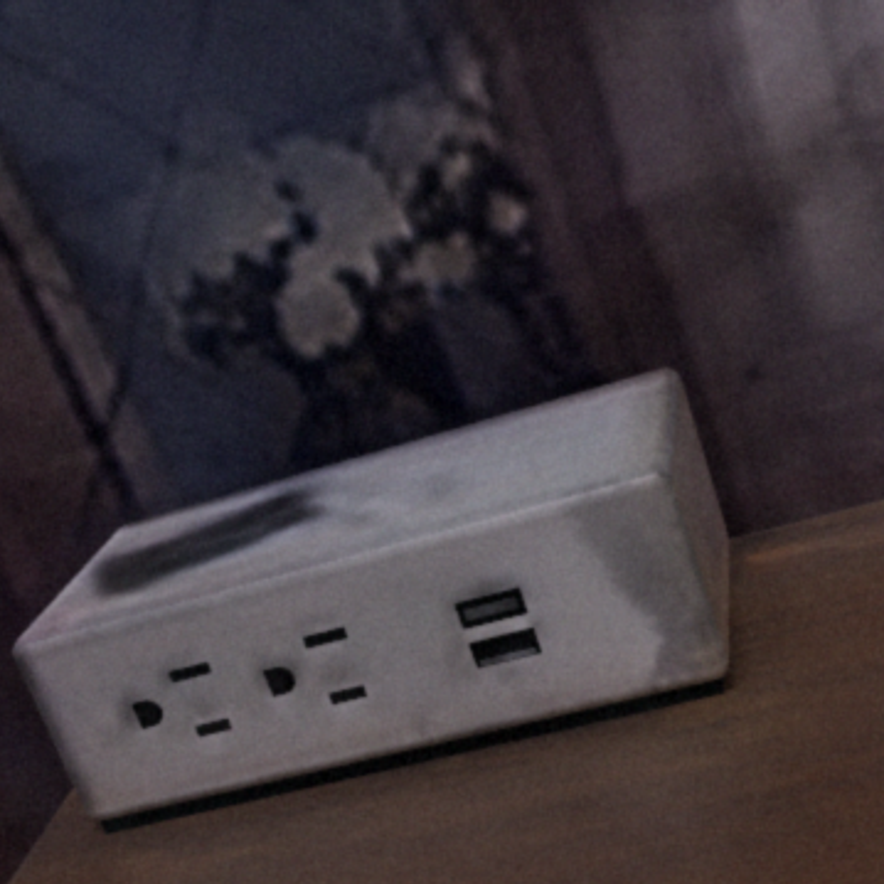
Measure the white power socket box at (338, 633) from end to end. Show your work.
Real size ≈ 14.4 cm
Endpoints: (44, 719), (723, 521)
Apparent size = √((723 - 44)² + (719 - 521)²) = 707 px
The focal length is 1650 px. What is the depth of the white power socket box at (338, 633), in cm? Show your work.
Depth = focal length · real size / apparent size = 1650 · 14.4 / 707 = 33.6 cm
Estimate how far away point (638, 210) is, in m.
0.361
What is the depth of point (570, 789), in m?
0.301
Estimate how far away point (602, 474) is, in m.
0.305
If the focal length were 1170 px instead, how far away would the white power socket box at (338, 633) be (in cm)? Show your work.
Depth = focal length · real size / apparent size = 1170 · 14.4 / 707 = 23.8 cm
